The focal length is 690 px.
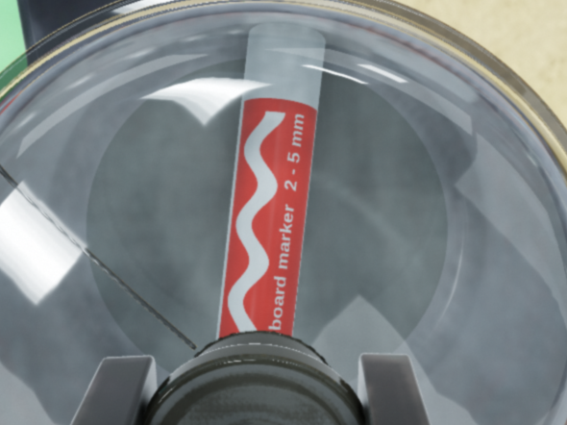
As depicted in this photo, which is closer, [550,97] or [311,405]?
[311,405]

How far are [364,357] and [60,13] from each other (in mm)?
75

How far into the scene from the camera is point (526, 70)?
17.5 cm

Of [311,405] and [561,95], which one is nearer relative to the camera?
[311,405]

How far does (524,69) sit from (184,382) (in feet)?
0.421

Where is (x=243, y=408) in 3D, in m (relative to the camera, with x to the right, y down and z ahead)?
(-0.005, 0.025, 0.089)

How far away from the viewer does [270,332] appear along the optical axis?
101mm

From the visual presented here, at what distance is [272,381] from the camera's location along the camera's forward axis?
87 mm

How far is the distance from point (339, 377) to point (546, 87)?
118mm

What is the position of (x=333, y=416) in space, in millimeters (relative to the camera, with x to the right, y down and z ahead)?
(7, 26, 89)

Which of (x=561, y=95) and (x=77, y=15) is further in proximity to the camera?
(x=561, y=95)

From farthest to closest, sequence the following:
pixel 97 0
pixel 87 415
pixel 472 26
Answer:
pixel 472 26 → pixel 97 0 → pixel 87 415

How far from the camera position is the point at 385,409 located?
8.4 cm

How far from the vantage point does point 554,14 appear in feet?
0.561

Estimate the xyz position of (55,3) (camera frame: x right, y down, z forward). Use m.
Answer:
(-0.038, -0.035, 0.114)

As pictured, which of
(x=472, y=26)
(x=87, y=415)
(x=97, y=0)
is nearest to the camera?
(x=87, y=415)

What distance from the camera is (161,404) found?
0.088 metres

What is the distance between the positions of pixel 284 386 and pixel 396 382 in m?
0.015

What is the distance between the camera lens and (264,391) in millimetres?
88

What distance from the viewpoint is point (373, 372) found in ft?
0.301

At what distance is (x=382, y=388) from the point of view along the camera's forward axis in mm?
88
